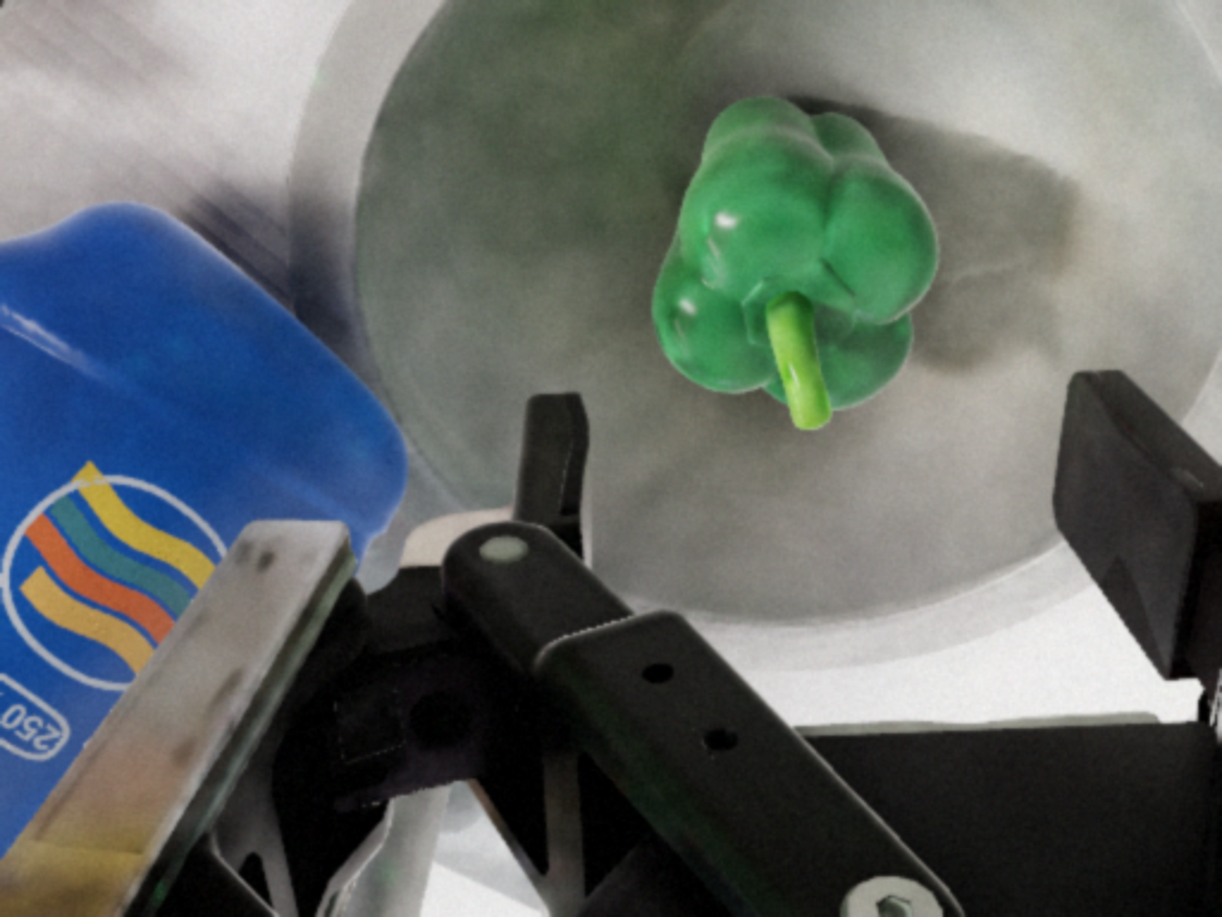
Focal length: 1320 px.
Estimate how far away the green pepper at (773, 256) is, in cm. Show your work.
Real size ≈ 4.2 cm
Opposite edges: (677, 225), (917, 303)
Size in the image = sqrt((917 - 677)^2 + (303 - 225)^2) = 252 px
Depth = focal length * real size / size in the image = 1320 * 4.2 / 252 = 22.0 cm
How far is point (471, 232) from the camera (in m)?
0.251
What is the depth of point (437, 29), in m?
0.205
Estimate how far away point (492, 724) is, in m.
0.124
